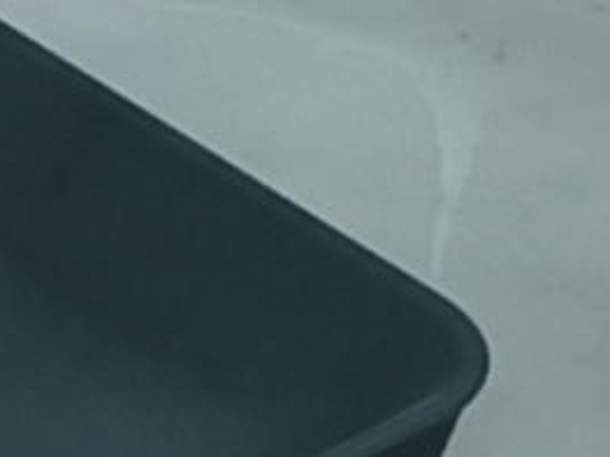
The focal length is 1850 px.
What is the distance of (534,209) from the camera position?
33.7cm

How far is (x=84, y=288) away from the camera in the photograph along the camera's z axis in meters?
0.28

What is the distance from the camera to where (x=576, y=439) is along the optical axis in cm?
27.8

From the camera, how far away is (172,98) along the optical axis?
36.6 cm

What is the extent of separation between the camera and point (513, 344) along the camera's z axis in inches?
11.77

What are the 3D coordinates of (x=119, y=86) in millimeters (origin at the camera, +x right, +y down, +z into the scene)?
(-37, -28, 369)

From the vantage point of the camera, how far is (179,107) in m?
0.36

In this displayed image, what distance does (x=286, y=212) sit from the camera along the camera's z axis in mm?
262

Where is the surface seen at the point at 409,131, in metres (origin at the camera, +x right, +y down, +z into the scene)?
(0.020, -0.019, 0.361)

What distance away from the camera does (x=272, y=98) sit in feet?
1.21

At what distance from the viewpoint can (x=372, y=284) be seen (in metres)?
0.25

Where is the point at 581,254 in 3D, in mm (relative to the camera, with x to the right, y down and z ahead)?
(48, 4, 325)
